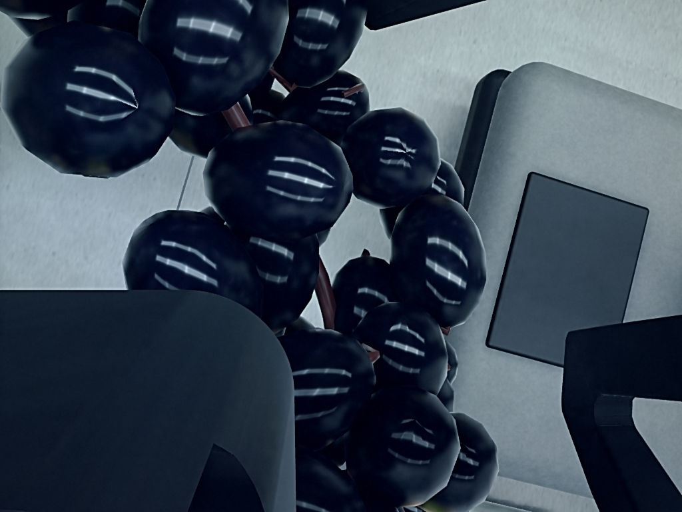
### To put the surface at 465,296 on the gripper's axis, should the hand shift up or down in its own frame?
Up

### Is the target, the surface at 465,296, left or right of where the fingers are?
Right

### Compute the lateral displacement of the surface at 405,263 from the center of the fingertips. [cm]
Right 1.8 cm

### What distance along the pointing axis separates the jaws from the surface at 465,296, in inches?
0.4 in

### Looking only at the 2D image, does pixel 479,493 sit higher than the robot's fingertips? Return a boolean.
False

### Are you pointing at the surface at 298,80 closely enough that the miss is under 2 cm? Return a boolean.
False

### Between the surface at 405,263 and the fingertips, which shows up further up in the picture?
The surface at 405,263

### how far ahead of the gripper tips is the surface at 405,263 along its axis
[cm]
1.4 cm

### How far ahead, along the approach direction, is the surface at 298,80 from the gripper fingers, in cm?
1.8 cm

